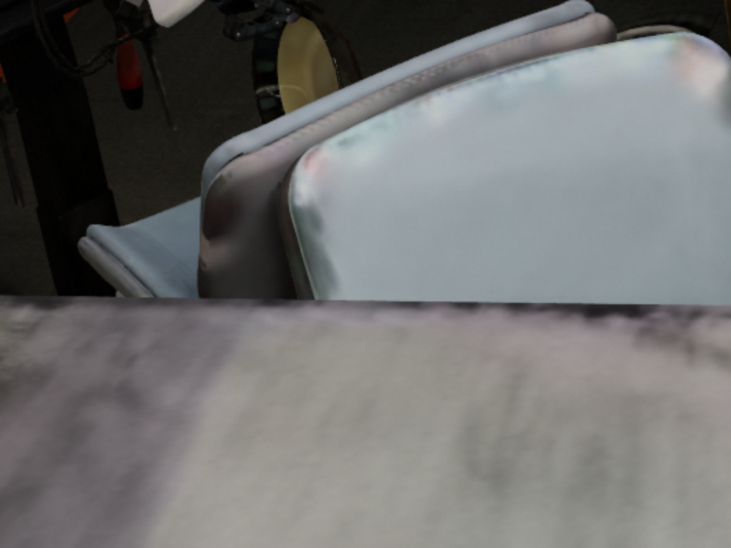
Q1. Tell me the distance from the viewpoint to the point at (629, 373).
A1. Seen from the camera, the point at (629, 373) lies at a depth of 7.9 feet.

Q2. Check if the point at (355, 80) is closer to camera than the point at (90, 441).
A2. no

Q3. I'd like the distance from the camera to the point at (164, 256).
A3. Along the camera's viewing axis, the point at (164, 256) is 11.2 feet out.

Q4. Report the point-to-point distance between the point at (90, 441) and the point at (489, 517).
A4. A string stretched from the point at (90, 441) to the point at (489, 517) would measure 1.2 feet.

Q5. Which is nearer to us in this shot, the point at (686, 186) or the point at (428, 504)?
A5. For the point at (686, 186) versus the point at (428, 504), closer to the camera is the point at (428, 504).

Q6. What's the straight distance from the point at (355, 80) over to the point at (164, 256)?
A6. The estimated distance from the point at (164, 256) to the point at (355, 80) is 0.9 feet.

